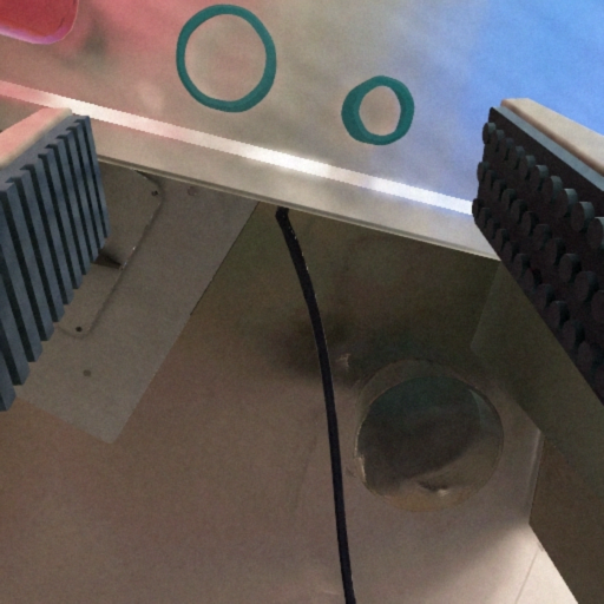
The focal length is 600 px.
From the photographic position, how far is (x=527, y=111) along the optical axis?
0.276 ft

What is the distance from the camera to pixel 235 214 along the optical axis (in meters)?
0.858

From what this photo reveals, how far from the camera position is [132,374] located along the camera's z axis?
3.023 ft

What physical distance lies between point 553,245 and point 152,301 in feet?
2.818

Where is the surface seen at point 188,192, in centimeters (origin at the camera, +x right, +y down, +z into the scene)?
(-16.1, -15.4, 84.8)

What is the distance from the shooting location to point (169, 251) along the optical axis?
87.0cm

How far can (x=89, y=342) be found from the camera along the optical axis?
0.905 m

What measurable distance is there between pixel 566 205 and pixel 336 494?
1.124 ft

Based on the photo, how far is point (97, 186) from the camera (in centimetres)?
9.2

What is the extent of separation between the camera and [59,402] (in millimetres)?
931

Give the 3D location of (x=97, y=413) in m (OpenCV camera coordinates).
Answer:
(-0.320, 0.174, 0.938)

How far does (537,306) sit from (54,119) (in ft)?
0.230

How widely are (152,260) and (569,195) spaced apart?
846 millimetres

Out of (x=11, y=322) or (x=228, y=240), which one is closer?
(x=11, y=322)

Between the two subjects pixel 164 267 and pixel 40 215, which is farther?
pixel 164 267

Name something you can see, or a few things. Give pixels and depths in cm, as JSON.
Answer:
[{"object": "teal ring", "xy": [260, 90], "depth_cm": 21.3}]

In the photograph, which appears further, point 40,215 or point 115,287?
point 115,287

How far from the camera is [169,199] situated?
2.788 feet
